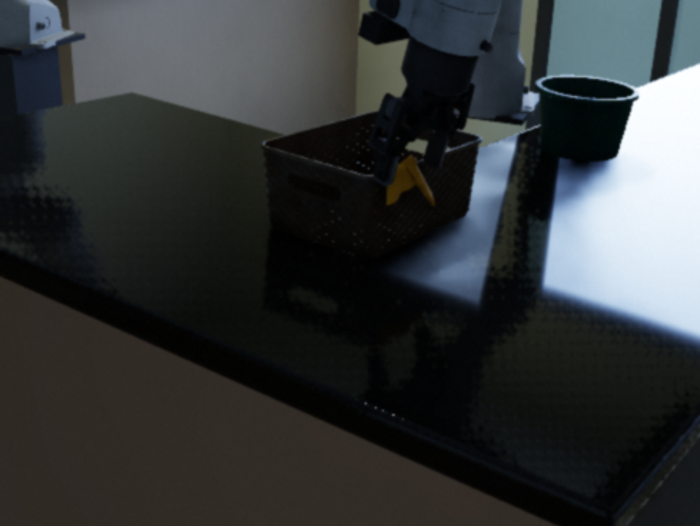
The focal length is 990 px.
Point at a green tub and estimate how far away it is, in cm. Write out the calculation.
Pixel: (574, 119)
Endpoints: (540, 118), (628, 118)
Apparent span = 628 - 540 = 88 px
Real span ~ 13.8 cm
Depth = focal length * real span / apparent span = 990 * 13.8 / 88 = 155.2 cm
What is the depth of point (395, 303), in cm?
104.4
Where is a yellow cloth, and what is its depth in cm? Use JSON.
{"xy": [407, 175], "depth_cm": 111.9}
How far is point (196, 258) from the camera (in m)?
1.11
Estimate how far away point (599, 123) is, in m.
1.53
